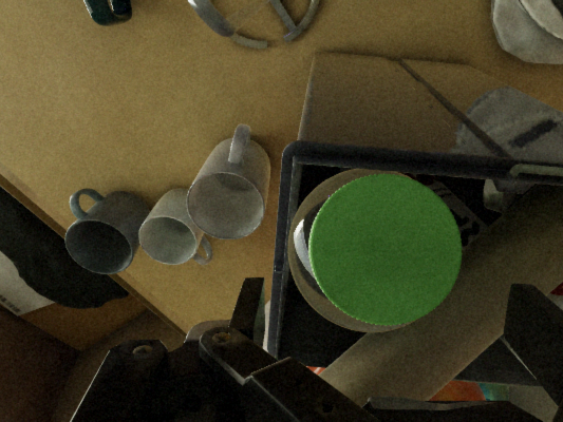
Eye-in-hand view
<question>0.41 m: is the gray blue mug at 125,212 farther than that from the camera?</question>
<answer>Yes.</answer>
<question>How much distance separates the camera from the point at 199,34?</question>
<answer>From the viewpoint of this photo, the point at 199,34 is 0.517 m away.</answer>
<question>Distance of the tall white mug at 226,214 from the lens?</question>
<answer>From the look of it, the tall white mug at 226,214 is 0.553 m from the camera.</answer>
<question>Report the depth value at the metal paper towel holder at 250,10.</question>
<answer>The metal paper towel holder at 250,10 lies at roughly 0.301 m from the camera.</answer>
<question>Along the viewing direction, how far away is the small white mug at 169,246?</question>
<answer>From where the picture was taken, the small white mug at 169,246 is about 0.613 m away.</answer>
